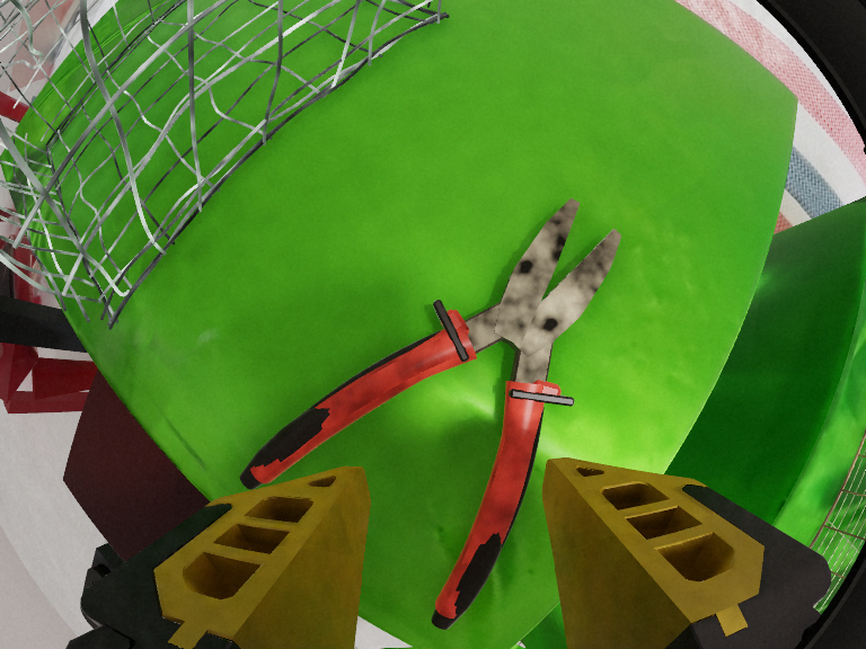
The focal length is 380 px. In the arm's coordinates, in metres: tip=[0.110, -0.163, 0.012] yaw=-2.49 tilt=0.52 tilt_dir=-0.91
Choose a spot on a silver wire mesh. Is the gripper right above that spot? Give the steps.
Silver wire mesh: pixel (84, 249)
Spot straight below the gripper: (454, 446)
Gap right in the picture ≈ -0.111 m
Gap up in the picture ≈ 0.065 m
Picture right, in the arm's axes = (cos(yaw), sin(yaw)) = (cos(-2.49), sin(-2.49)) = (-0.795, -0.606)
Picture up, in the arm's axes = (-sin(yaw), cos(yaw)) = (0.606, -0.795)
Move = gap right × picture right + gap up × picture up = -0.111 × (-0.795, -0.606) + 0.065 × (0.606, -0.795) = (0.128, 0.016) m
Target = tip + move = (0.110, -0.163) + (0.128, 0.016) = (0.238, -0.147) m
Distance to move = √(0.128² + 0.016²) = 0.129 m
Lined up (within 0.02 m)? 0.129 ≥ 0.02, so no
